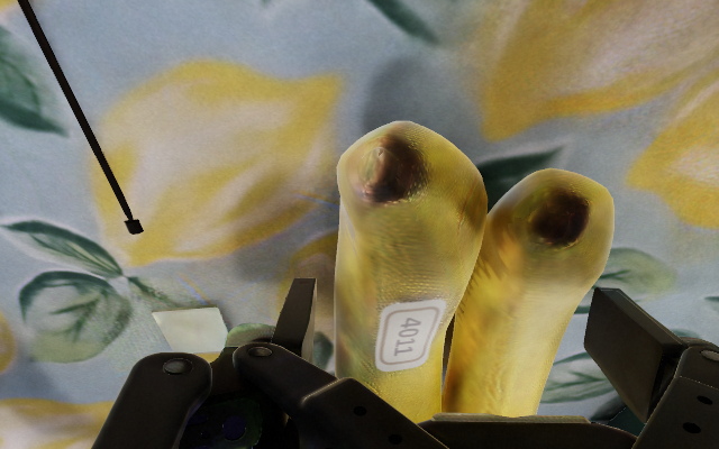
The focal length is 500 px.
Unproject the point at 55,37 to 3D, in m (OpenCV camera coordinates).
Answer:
(-0.075, -0.046, 0.124)

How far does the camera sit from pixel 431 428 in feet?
0.30

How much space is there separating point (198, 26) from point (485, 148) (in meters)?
0.08

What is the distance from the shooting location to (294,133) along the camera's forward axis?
0.14 m

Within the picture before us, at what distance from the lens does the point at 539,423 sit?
9.5 centimetres

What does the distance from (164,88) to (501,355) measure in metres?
0.12

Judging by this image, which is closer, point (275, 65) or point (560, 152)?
point (275, 65)

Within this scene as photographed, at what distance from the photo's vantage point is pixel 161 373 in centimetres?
10.3

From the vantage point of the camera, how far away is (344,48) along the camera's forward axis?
0.383 ft

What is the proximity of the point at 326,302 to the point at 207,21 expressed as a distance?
10.2 centimetres

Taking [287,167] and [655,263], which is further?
[655,263]

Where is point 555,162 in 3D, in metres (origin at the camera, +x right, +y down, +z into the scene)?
(0.058, -0.018, 0.149)

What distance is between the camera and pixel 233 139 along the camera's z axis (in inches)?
5.45

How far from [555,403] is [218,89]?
191 millimetres

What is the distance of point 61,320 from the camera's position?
18.6 centimetres

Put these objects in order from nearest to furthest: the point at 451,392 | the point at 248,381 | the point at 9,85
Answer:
the point at 248,381 → the point at 9,85 → the point at 451,392

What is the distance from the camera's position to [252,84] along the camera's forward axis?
0.410 feet
